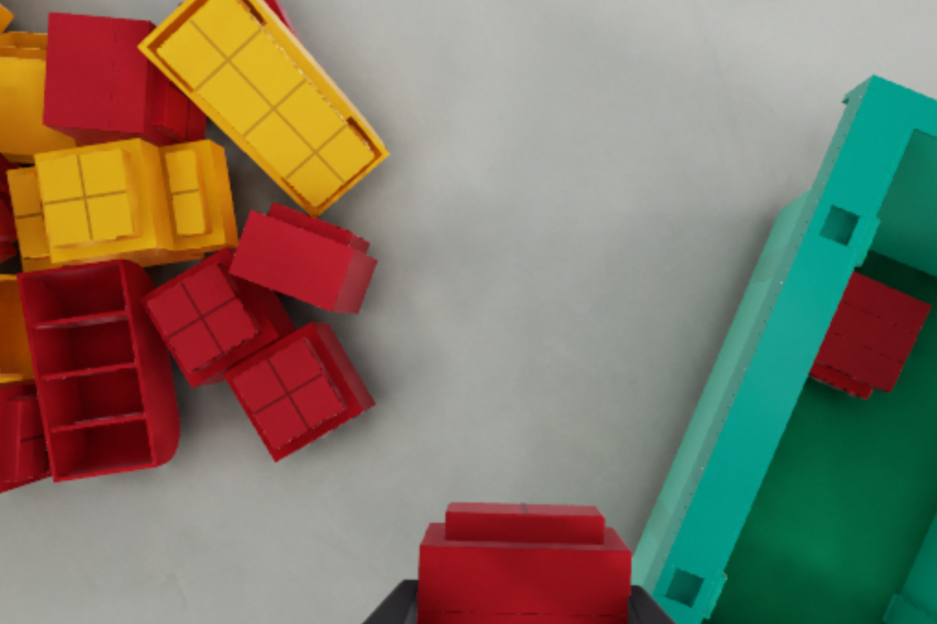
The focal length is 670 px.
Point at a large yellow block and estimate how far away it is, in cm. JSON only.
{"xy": [260, 91], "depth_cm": 18.4}
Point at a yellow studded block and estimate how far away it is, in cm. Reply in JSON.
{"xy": [148, 223], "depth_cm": 19.3}
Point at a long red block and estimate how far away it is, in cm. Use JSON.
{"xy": [102, 339], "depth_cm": 21.8}
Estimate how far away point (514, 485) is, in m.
0.224
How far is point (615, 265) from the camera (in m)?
0.221
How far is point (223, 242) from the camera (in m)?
0.202
